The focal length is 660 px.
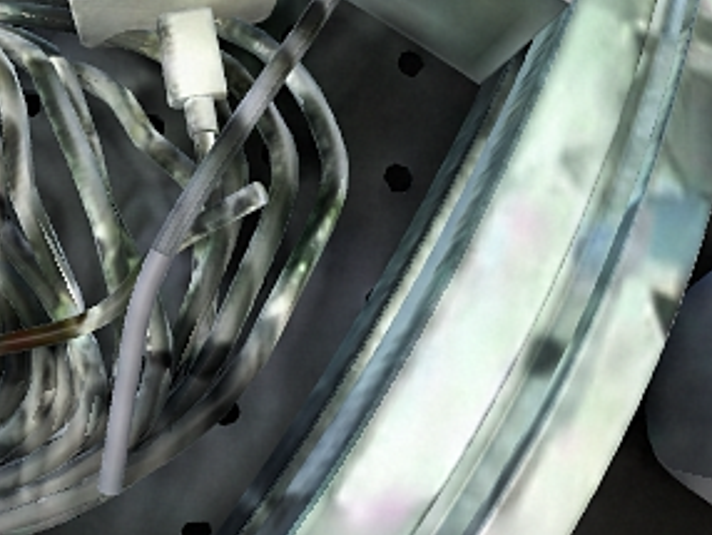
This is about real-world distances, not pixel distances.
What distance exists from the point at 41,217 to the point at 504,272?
7.5cm

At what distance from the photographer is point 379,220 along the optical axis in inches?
5.11

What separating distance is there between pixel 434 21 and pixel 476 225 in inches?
2.06

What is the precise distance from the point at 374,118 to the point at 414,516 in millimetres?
78

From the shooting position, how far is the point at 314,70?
0.424ft

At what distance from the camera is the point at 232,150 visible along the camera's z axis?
0.096 m

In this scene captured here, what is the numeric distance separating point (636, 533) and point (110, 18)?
0.563 feet

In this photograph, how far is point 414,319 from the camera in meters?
0.092

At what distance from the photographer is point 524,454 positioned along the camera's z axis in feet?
0.301

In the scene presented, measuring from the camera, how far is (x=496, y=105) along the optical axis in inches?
4.78

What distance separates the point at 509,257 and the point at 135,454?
67 millimetres

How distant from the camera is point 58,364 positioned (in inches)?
4.12

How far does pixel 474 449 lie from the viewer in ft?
0.336

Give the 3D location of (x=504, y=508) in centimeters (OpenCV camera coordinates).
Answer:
(2.2, 3.4, 9.0)

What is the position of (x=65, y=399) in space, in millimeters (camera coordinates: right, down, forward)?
(-49, 24, 105)

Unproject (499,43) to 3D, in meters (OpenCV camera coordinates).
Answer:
(0.029, -0.041, 0.120)

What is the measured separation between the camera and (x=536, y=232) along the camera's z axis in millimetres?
94

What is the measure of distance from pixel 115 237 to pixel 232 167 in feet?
0.079
